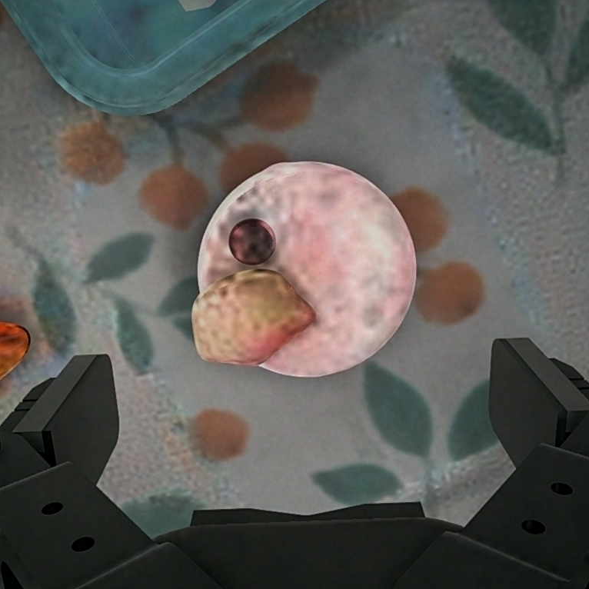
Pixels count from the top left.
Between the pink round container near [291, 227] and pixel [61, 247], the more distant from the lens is pixel [61, 247].
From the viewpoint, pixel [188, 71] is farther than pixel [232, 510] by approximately 0.069 m.
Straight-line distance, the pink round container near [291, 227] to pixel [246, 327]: 0.031 m.
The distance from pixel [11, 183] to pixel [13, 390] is 0.073 m.
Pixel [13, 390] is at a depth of 0.232 m.
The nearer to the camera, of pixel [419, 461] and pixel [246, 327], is pixel [246, 327].
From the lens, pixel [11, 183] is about 0.212 m away.
